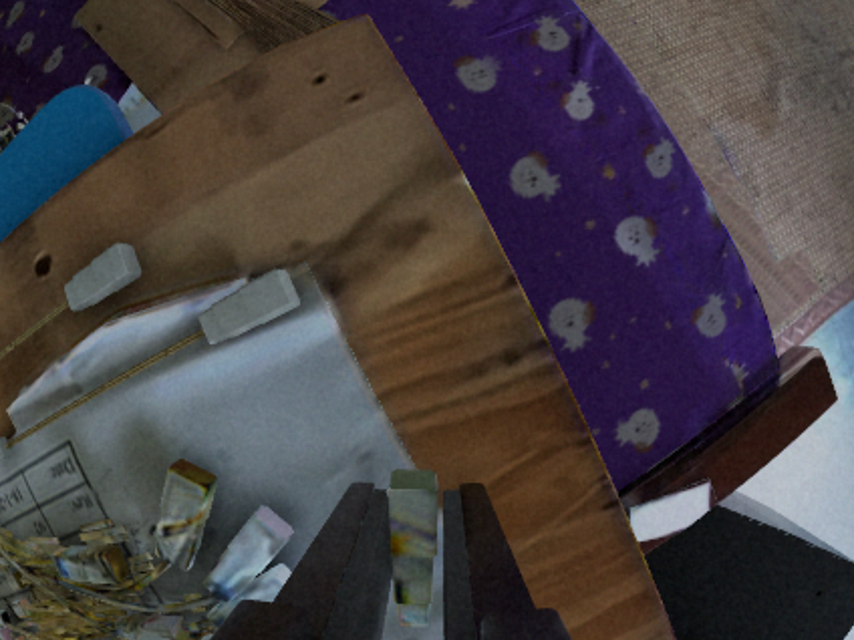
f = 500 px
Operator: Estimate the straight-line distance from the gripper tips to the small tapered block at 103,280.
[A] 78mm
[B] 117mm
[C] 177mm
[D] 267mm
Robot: B
